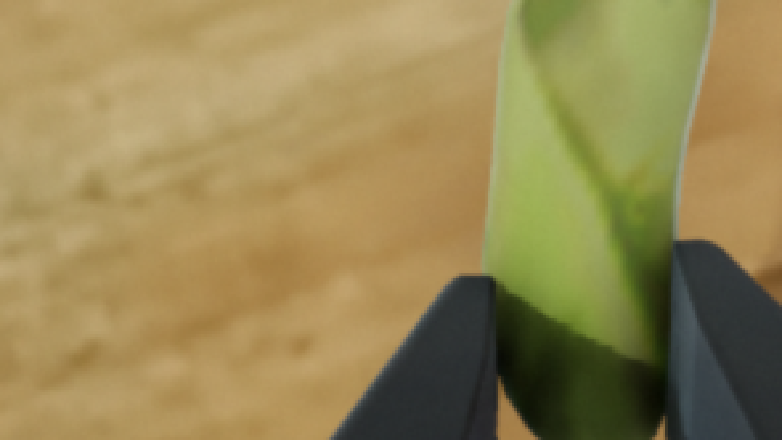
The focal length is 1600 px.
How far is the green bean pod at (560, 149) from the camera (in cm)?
10.8
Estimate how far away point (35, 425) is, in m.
0.182
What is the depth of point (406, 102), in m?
0.171
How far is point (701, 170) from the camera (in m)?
0.174
